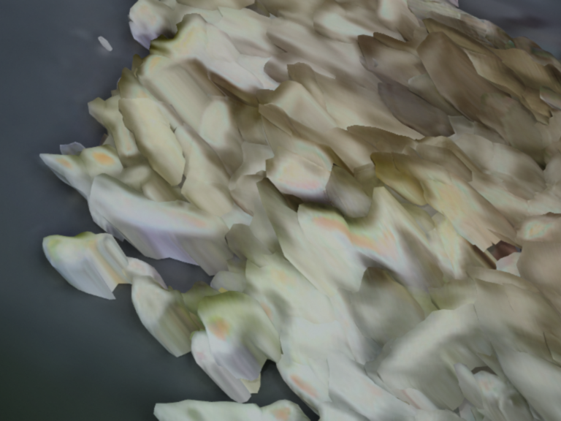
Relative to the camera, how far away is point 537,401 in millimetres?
886

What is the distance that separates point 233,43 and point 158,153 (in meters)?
0.081

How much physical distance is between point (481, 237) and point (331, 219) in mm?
58

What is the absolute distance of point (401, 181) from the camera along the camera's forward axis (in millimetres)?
960

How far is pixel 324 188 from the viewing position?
0.965 m

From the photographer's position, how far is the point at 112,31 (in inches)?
41.18

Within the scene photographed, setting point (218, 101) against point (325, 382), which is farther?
point (218, 101)

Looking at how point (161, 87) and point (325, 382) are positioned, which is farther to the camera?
point (161, 87)

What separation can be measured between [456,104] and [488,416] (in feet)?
0.552

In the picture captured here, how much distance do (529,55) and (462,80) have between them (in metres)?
0.034

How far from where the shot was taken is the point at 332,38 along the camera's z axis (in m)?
1.035

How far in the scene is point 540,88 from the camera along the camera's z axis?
1.012m

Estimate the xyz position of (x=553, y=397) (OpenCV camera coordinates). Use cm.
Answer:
(9.9, 6.8, 88.8)

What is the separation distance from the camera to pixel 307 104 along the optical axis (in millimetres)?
994

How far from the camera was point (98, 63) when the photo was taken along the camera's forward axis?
1031mm

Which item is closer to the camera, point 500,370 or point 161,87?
point 500,370

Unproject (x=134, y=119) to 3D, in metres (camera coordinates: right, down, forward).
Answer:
(-0.059, -0.037, 0.989)

